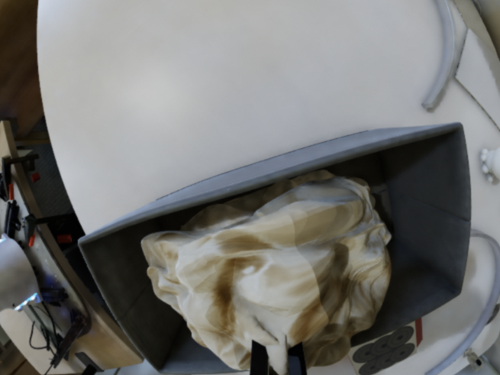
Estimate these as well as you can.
### up or down in the picture so the gripper points at the flat white sheet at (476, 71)
1) down
2) up
2)

### I need the approach-axis distance from the fingertips to the flat white sheet.
1) 0.078 metres
2) 0.161 metres
2)

### Should the end effector go left or right so it's aligned with the flat white sheet?
1) left
2) right
2)

